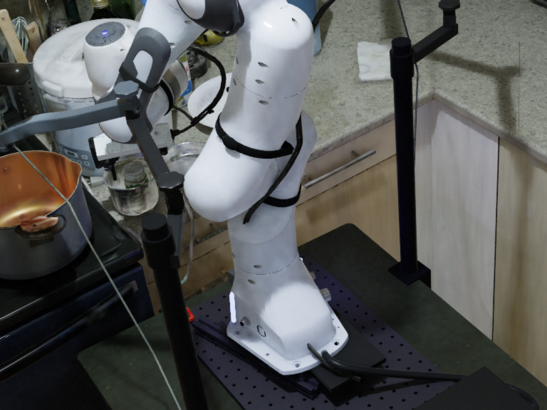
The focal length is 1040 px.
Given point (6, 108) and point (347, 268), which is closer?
point (6, 108)

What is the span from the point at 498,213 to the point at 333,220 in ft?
1.213

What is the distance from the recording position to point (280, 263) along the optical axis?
1713mm

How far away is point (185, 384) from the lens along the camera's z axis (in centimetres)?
141.3

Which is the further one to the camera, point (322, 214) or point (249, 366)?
point (322, 214)

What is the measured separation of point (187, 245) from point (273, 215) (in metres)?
0.472

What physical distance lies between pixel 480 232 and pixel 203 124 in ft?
2.330

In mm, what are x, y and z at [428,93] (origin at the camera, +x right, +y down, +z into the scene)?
(341, -245, 2300)

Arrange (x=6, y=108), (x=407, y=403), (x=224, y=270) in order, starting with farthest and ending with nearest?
(x=224, y=270) > (x=407, y=403) > (x=6, y=108)

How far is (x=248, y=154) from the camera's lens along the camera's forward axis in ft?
5.024

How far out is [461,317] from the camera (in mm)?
1876

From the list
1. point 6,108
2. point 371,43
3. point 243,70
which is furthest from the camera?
point 371,43

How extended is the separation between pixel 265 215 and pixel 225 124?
0.203m

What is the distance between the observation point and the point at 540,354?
8.052ft

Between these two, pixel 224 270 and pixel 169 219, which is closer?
pixel 169 219

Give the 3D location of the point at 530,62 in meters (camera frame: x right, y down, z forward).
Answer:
(0.578, -0.321, 2.347)

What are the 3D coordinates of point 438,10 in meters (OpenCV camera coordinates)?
(0.407, -0.480, 2.577)

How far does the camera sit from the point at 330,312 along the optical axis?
175.5 cm

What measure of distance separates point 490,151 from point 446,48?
305 millimetres

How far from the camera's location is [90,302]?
6.254 ft

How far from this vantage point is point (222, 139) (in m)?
1.527

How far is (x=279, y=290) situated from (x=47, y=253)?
1.383 ft

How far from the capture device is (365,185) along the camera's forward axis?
2387mm
